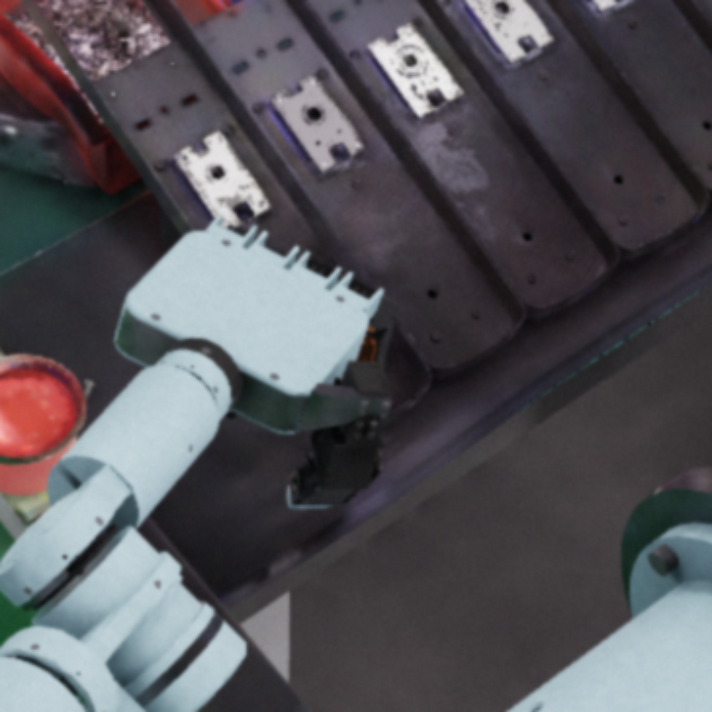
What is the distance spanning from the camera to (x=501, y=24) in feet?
5.631

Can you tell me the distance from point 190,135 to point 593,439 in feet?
3.248

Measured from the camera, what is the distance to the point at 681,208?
5.593 ft

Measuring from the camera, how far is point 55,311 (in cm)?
165.2

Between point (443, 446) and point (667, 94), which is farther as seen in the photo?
point (667, 94)

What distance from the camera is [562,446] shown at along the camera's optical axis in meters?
2.551

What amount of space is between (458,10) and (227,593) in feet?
1.361

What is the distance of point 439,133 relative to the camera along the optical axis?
5.530 feet

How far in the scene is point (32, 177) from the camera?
1735 mm

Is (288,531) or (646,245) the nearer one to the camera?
(288,531)

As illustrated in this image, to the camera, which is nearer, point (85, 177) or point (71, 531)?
point (71, 531)

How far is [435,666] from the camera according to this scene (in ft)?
7.889

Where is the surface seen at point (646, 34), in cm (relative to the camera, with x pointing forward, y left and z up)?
(174.9, -18.2, 20.1)

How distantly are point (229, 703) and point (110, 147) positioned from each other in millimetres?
390

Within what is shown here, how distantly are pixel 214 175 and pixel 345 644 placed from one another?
0.860 m

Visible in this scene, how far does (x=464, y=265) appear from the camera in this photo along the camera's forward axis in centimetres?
165.5

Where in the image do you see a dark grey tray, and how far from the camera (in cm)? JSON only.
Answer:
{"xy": [403, 253], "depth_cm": 164.8}

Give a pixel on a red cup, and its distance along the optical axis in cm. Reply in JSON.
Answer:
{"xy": [16, 452], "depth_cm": 151.3}

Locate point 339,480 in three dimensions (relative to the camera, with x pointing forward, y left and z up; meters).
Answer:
(1.412, 0.008, -0.063)
